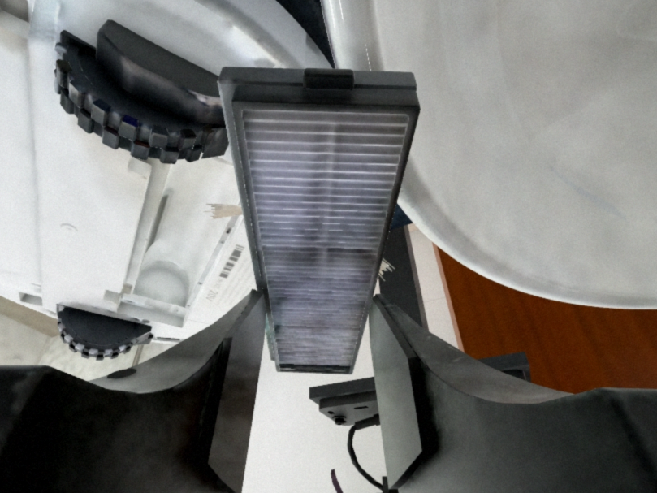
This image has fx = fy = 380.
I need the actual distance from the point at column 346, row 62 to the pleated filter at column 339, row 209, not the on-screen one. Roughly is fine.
2 inches.
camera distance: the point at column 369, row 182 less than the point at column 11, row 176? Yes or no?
Yes.
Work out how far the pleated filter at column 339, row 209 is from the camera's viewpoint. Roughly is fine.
4 inches.
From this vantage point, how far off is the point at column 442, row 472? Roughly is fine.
3 inches.
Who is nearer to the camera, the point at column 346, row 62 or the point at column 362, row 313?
The point at column 346, row 62.
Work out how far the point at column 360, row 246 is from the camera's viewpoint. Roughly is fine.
5 inches.
